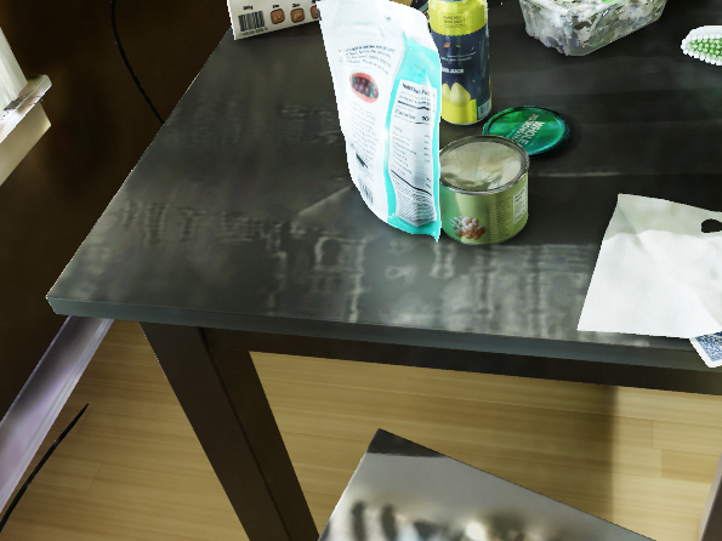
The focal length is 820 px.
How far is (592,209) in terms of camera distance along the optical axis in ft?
2.494

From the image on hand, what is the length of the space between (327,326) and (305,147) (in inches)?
10.46

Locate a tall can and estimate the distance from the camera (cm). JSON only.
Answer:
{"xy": [458, 20], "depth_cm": 80.0}

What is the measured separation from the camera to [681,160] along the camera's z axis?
791mm

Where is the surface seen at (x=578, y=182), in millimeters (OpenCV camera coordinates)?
(210, -85, 791)

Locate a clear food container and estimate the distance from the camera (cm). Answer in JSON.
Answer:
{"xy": [593, 35], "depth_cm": 93.2}

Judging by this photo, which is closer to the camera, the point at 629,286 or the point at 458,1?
the point at 629,286

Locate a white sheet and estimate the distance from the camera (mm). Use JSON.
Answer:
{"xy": [714, 282], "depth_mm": 660}

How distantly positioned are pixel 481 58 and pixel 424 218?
7.71 inches

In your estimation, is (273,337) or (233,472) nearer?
(273,337)

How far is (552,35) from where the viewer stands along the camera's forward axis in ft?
3.141

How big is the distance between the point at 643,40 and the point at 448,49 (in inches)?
11.03

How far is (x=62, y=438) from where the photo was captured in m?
1.611

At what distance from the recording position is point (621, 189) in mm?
774

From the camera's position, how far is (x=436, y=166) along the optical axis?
70.7 cm

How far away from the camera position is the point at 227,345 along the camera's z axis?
84.8 cm

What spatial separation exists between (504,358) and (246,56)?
554mm

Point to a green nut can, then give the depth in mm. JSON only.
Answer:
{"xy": [477, 227], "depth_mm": 732}

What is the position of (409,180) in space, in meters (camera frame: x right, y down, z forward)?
(0.043, -0.080, 0.731)

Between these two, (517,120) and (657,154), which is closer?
(657,154)

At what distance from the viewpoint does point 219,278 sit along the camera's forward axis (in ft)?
2.526

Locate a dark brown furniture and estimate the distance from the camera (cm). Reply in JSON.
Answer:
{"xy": [718, 519], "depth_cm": 120.1}
